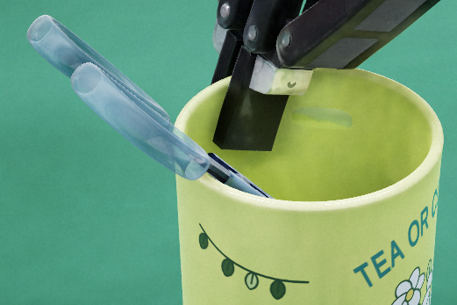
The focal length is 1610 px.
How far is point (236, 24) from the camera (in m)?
0.533
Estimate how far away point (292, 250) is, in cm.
48.4
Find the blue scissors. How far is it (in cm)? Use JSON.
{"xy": [94, 80], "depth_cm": 42.9}
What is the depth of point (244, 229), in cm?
48.5
